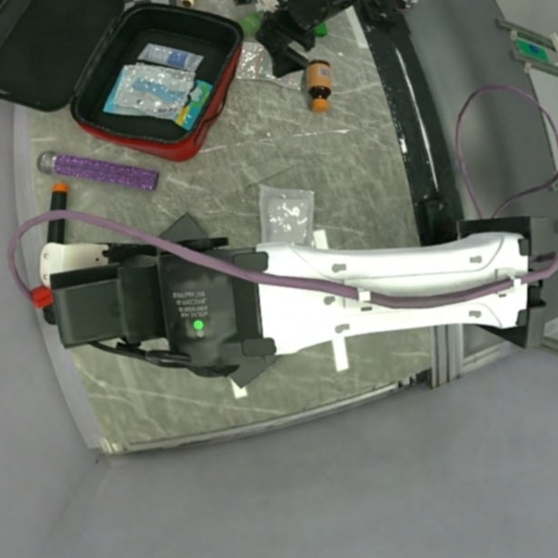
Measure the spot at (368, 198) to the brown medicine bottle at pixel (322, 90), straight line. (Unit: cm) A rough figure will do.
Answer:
approx. 22 cm
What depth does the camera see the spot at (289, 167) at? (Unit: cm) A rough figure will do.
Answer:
approx. 55 cm
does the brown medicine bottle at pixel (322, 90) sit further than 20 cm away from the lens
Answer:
yes
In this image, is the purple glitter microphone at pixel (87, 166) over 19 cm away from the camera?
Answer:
yes
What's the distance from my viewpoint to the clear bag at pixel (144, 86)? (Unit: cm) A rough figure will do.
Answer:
approx. 44 cm
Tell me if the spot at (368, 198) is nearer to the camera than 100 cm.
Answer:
yes
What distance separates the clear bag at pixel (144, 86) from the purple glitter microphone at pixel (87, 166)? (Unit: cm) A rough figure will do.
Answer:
approx. 16 cm
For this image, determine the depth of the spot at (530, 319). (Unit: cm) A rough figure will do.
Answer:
approx. 18 cm
